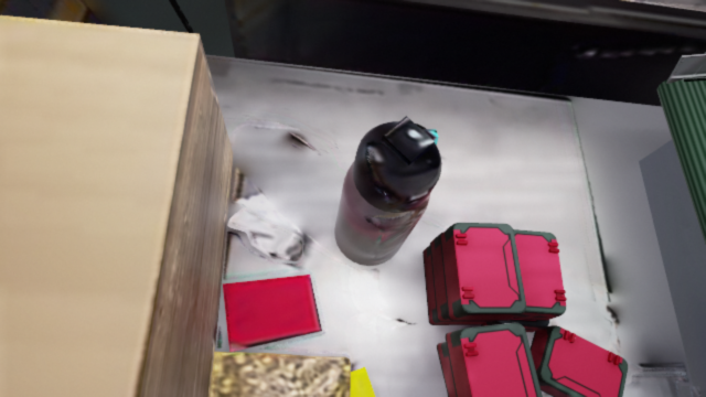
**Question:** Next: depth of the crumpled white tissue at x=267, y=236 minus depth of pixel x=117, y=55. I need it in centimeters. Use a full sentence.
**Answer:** The depth of the crumpled white tissue at x=267, y=236 exceeds that of pixel x=117, y=55 by 17.3 cm.

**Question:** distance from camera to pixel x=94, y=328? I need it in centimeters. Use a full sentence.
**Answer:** The distance between the lens and pixel x=94, y=328 is 31.6 cm.

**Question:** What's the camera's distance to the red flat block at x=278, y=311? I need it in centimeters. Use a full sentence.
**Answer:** The picture puts the red flat block at x=278, y=311 at a depth of 55.9 cm.

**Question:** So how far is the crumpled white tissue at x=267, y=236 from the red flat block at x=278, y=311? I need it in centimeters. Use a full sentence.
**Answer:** From the crumpled white tissue at x=267, y=236 to the red flat block at x=278, y=311 it is 9.6 cm.

